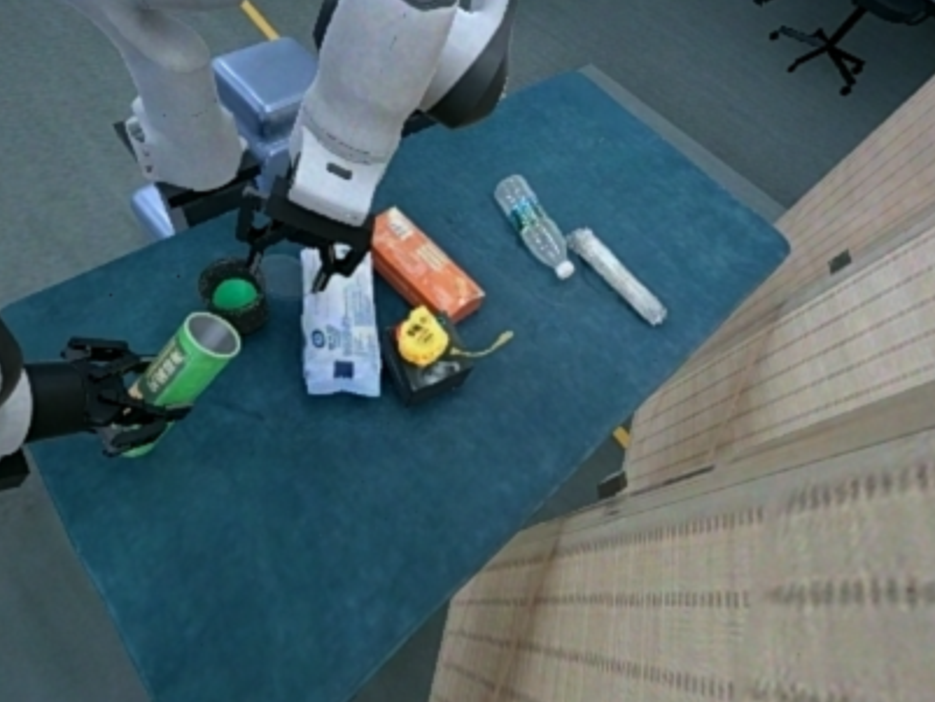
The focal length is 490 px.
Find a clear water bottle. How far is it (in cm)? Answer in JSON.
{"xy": [521, 208], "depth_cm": 93.3}
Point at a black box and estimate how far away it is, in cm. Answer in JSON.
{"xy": [444, 367], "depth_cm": 71.5}
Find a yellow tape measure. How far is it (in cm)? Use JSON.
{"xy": [423, 344], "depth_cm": 68.8}
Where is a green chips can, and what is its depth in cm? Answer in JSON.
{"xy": [199, 364], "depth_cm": 53.7}
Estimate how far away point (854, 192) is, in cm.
115.3
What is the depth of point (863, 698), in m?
0.287
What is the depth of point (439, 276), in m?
0.820
